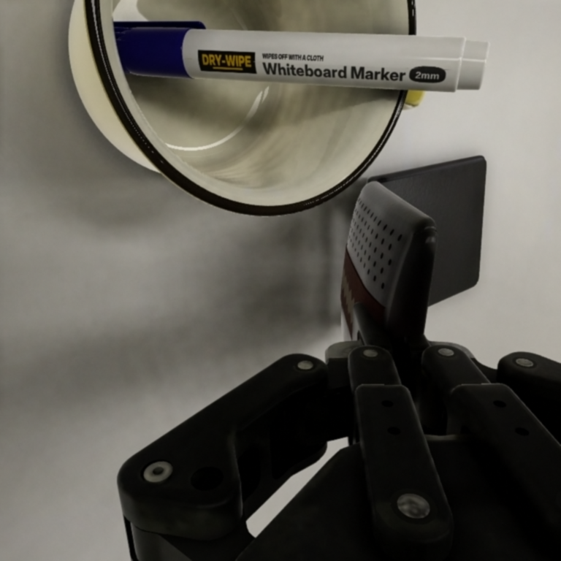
The estimated distance from the striped wallet at pixel (443, 213) to the white marker at pixel (449, 69) is 157 mm.
The white marker at pixel (449, 69) has a depth from the camera of 129 mm.
Relative to the camera, pixel (524, 140) sits at a depth of 313 mm.
